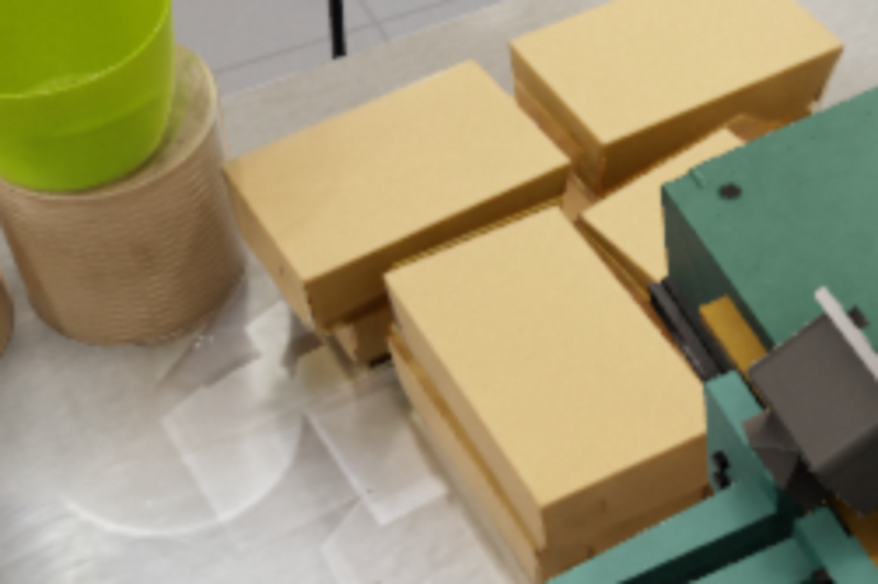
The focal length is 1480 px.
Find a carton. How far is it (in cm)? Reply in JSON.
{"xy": [494, 305], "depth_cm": 65.3}
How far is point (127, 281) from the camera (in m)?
0.754
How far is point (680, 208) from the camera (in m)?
0.290
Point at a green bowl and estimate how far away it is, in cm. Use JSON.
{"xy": [43, 50], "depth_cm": 74.6}
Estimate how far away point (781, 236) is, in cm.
28.1
